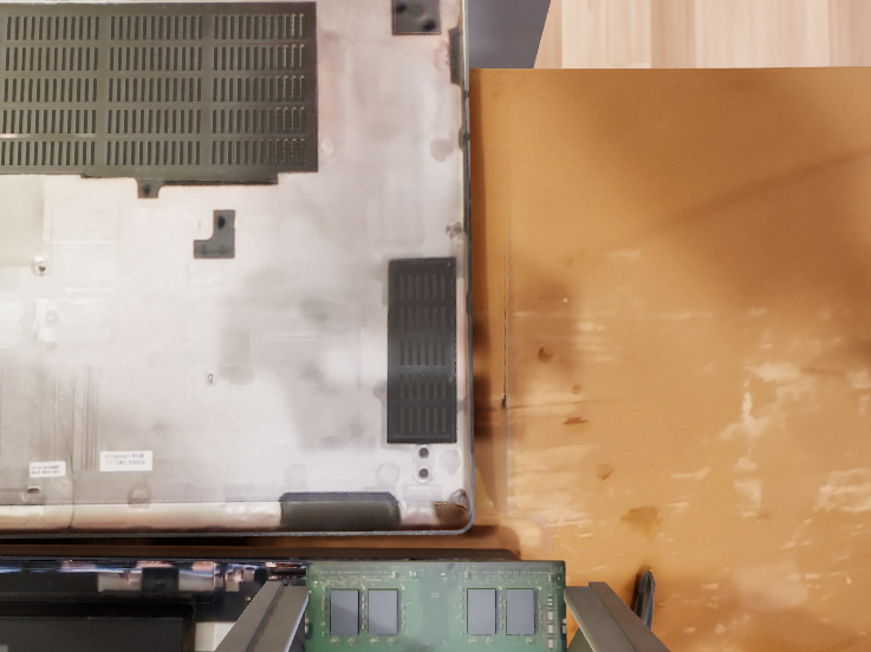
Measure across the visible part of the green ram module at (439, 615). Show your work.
Actual size ~ 7.1 cm
Endpoints: (304, 615), (565, 615)
Apparent size = 565 - 304 = 261 px
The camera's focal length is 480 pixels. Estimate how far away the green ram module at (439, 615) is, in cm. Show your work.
Distance = focal length * actual size / apparent size = 480 * 7.1 / 261 = 13.1 cm
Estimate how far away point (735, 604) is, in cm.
21.0
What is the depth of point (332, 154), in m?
0.217
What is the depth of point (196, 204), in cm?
21.5
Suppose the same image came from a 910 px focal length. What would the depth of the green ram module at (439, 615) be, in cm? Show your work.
Distance = focal length * actual size / apparent size = 910 * 7.1 / 261 = 24.8 cm
